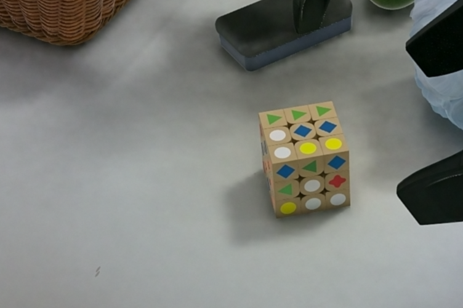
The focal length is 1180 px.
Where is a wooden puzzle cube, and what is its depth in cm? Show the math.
Location: (300, 133)
Opposite edges: (297, 106), (314, 212)
Size in pixels = √((314 - 297)² + (212 - 106)²) = 107 px
Physical size ≈ 7.8 cm
Distance from the camera = focal length · physical size / size in pixels = 1180 · 7.8 / 107 = 86.0 cm
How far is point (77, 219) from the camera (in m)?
0.864
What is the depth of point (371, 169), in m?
0.894
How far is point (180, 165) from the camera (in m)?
0.904
